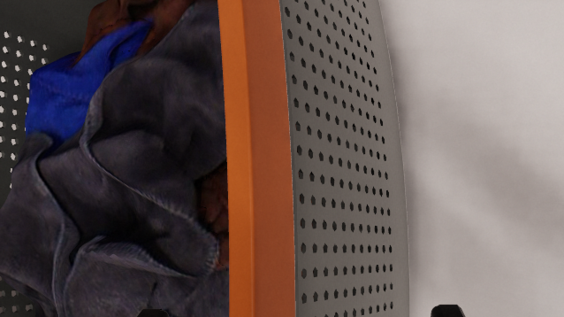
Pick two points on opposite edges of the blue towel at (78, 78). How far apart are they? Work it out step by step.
Physical size ≈ 10.1 cm
Edges: (24, 120), (151, 23)
Apparent size = √((151 - 24)² + (120 - 23)²) = 160 px
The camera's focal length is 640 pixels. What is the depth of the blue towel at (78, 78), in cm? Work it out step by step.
Depth = focal length · physical size / apparent size = 640 · 10.1 / 160 = 40.4 cm
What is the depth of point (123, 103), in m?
0.364
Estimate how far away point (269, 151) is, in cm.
22.4
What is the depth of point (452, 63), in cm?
39.0
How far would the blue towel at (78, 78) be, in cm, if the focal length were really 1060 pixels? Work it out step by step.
Depth = focal length · physical size / apparent size = 1060 · 10.1 / 160 = 66.9 cm
